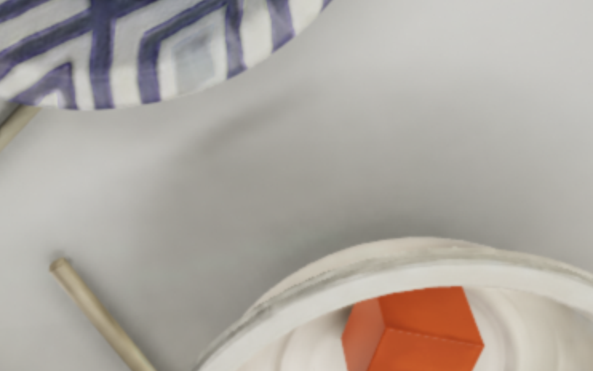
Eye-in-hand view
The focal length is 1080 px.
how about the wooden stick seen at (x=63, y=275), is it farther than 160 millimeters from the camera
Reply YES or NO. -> YES.
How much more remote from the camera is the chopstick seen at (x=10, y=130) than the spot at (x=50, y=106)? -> 41 millimeters.
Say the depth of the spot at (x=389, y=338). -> 300 millimeters.
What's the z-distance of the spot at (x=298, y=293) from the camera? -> 262 millimeters.
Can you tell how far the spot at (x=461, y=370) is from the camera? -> 308 millimeters.
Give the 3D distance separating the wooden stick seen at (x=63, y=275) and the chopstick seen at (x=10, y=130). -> 50 millimeters.
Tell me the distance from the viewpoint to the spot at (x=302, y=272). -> 298 millimeters.
